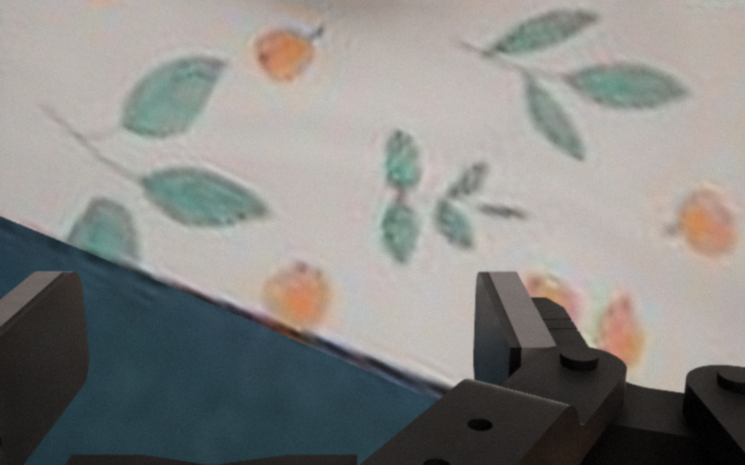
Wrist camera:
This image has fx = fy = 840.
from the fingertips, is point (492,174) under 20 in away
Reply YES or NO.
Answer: YES.
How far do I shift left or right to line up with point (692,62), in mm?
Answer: For point (692,62): 141 mm right.
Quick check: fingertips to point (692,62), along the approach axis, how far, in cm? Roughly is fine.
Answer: Roughly 19 cm.
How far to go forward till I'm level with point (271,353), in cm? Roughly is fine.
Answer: Roughly 13 cm ahead of the tips.
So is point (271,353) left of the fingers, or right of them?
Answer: left
